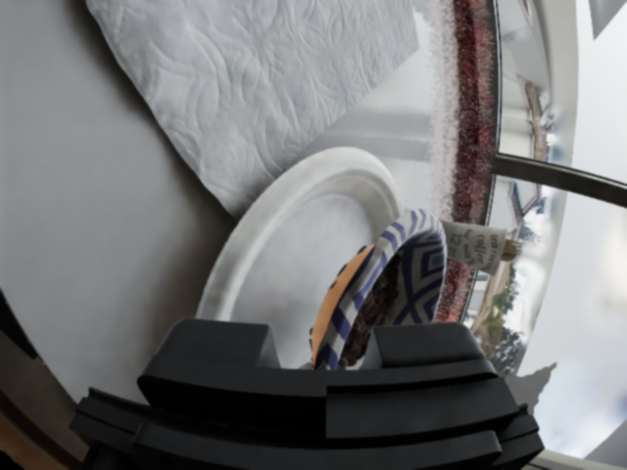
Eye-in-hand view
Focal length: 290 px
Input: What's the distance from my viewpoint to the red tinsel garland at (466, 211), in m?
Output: 0.516 metres.
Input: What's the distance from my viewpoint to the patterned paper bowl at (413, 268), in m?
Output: 0.207 metres.
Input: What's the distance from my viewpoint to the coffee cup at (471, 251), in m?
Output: 0.416 metres.
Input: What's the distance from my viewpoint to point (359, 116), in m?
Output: 0.191 metres.
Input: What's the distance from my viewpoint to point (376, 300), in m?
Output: 0.196 metres.
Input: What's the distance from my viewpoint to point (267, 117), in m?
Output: 0.129 metres.
